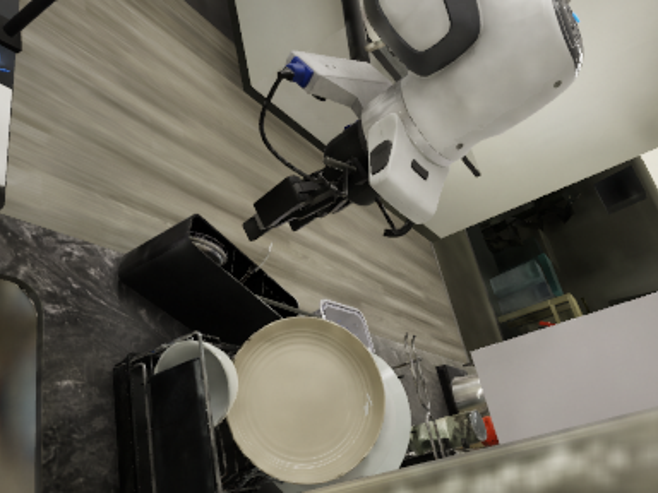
[request] I need to know: is the beige plate at (307, 430) nearer the camera than point (360, 89) is? Answer yes or no.
[reply] No
[request] What's the as-the-crow-flies distance from the beige plate at (307, 430) to point (40, 137)? I need it in centimetres.
[reply] Around 166.6 cm
[request] does point (17, 47) sit further than 40 cm away from the lens
Answer yes or no.
[reply] Yes
[request] How far is point (17, 47) away from point (406, 14)? I need it in centimetres.
[reply] Around 86.3 cm
[request] Relative to the camera, is point (213, 350) farther off than point (40, 137)? Answer yes or no.
[reply] No
[request] What distance separates point (170, 327) from the camera? I need it in centimetres.
[reply] Around 91.9 cm
